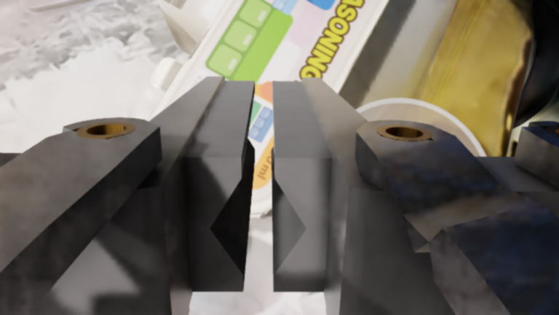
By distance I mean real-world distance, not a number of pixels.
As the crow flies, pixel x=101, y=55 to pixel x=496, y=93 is 31 cm.
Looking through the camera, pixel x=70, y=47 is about 33 cm away.
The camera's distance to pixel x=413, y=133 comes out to 5 cm.
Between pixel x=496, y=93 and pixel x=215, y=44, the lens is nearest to pixel x=215, y=44.
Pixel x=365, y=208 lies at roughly 4 cm from the camera.
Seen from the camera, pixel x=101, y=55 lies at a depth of 33 cm.
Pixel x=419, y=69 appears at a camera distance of 35 cm.
